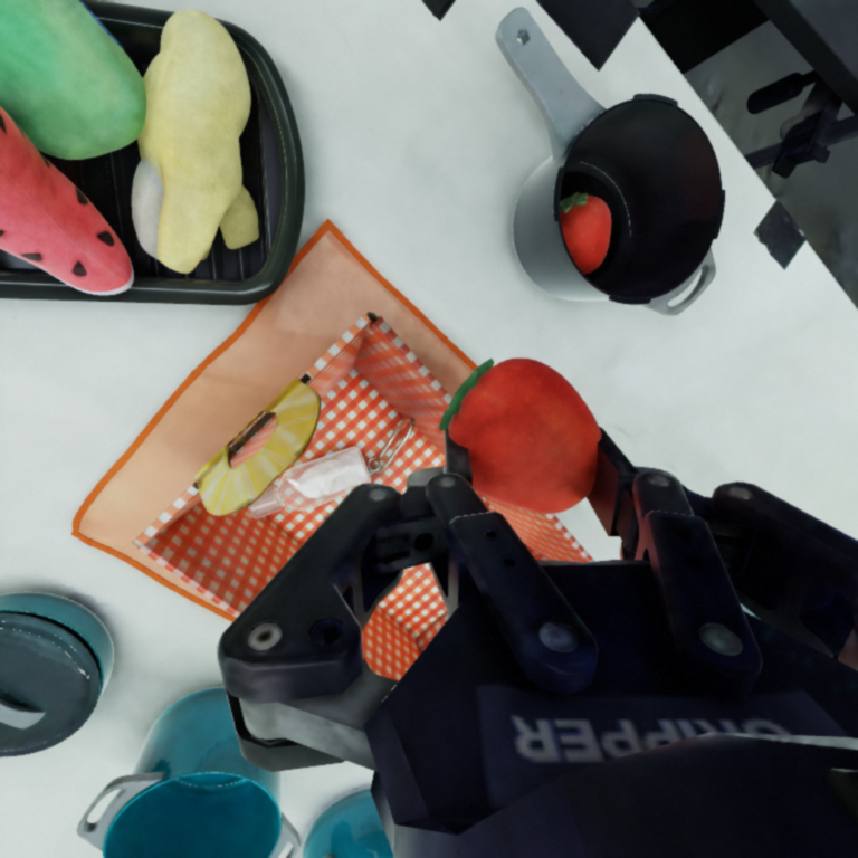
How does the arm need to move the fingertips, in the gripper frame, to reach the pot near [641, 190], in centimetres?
12.6 centimeters to the right, 9.6 centimeters up, 23.8 centimeters forward.
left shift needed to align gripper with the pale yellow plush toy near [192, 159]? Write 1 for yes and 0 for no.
1
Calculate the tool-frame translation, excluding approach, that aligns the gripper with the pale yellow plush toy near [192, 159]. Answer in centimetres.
15.5 centimeters to the left, 10.5 centimeters up.
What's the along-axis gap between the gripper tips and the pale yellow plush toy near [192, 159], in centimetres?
Approx. 12.4 centimeters.
